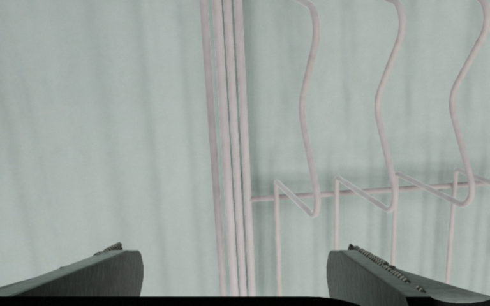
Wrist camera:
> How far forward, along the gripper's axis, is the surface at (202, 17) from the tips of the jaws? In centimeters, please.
Approx. 4.4 cm
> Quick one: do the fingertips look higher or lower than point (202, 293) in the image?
Higher
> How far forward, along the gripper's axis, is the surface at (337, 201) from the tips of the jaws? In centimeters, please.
Approx. 10.1 cm
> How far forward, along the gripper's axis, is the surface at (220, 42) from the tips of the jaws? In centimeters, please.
Approx. 7.2 cm
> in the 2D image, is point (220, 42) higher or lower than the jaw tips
Higher
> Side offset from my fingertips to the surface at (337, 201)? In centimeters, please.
5.0 cm right
